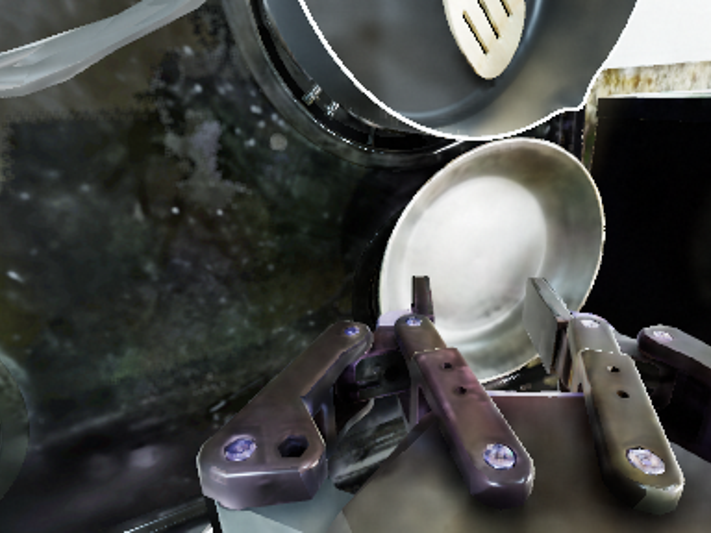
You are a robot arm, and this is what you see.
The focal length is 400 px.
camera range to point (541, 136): 345mm.
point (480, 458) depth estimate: 68mm.
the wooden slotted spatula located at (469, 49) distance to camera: 260mm.
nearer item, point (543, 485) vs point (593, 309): Point (543, 485).
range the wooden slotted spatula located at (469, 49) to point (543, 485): 267mm.
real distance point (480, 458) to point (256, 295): 273mm.
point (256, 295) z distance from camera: 323mm.
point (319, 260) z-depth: 327mm.
